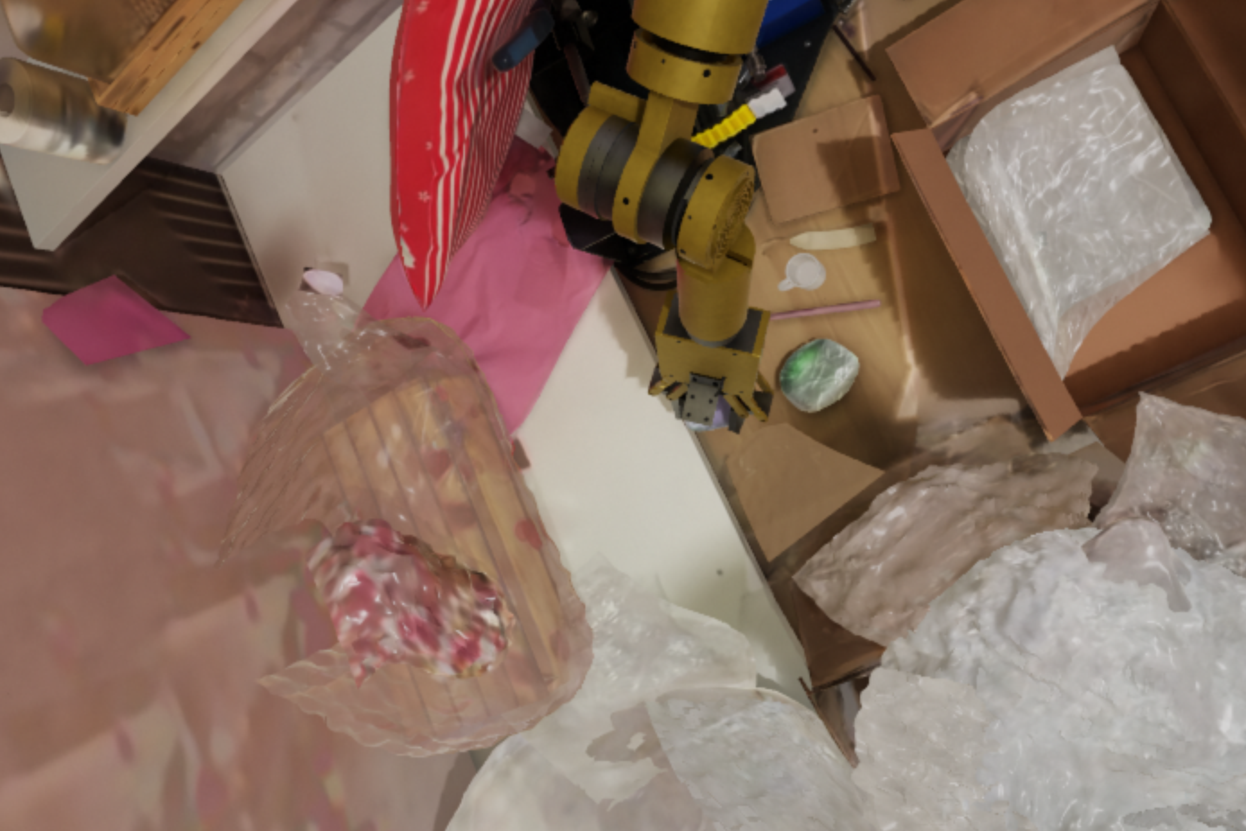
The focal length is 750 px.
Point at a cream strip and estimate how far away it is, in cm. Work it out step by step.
Pixel: (853, 236)
Opposite edges: (792, 244), (874, 233)
Apparent size = √((874 − 792)² + (244 − 233)²) = 83 px
True size ≈ 8.4 cm
Depth = focal length × true size ÷ apparent size = 750 × 8.4 ÷ 83 = 75.9 cm
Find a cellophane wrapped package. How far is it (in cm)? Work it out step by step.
Pixel: (473, 569)
Opposite edges: (302, 373), (467, 750)
Apparent size = √((467 − 302)² + (750 − 373)²) = 412 px
True size ≈ 45.8 cm
Depth = focal length × true size ÷ apparent size = 750 × 45.8 ÷ 412 = 83.4 cm
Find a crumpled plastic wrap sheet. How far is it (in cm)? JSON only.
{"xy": [918, 724], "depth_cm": 54.1}
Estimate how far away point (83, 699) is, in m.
0.651
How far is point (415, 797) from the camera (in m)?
0.876
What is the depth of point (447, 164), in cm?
69.9
